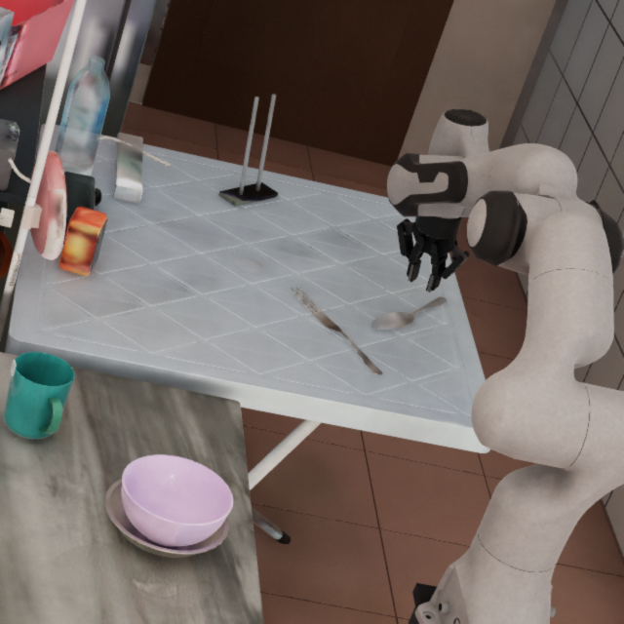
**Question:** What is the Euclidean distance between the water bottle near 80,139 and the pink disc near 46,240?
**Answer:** 0.42 m

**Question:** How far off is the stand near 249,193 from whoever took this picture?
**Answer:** 3.36 m

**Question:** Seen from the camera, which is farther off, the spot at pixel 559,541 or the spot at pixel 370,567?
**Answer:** the spot at pixel 370,567

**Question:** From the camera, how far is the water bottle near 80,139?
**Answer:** 3.17 m

